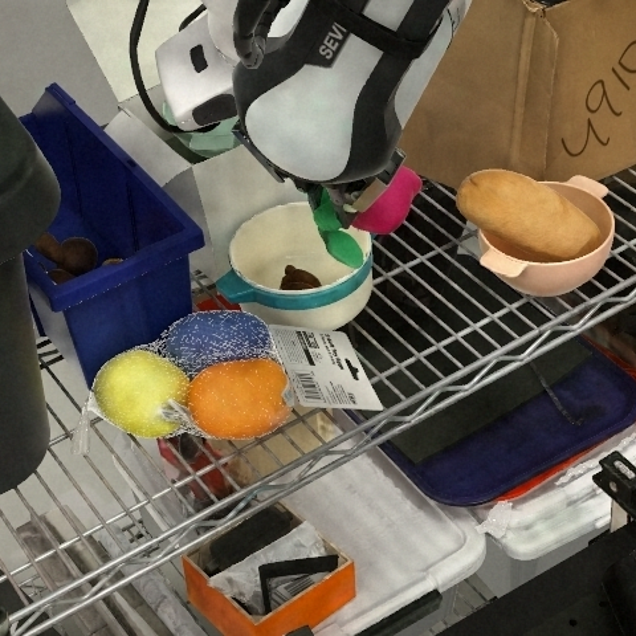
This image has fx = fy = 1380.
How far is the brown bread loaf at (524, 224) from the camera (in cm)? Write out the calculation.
True size ≈ 5.9 cm
Endpoints: (514, 246), (545, 185)
Apparent size = √((545 − 514)² + (246 − 185)²) = 68 px
Depth = focal length × true size ÷ apparent size = 1380 × 5.9 ÷ 68 = 119.7 cm
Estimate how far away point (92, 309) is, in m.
1.093
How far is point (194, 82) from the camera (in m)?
0.897
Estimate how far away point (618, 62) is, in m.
1.261
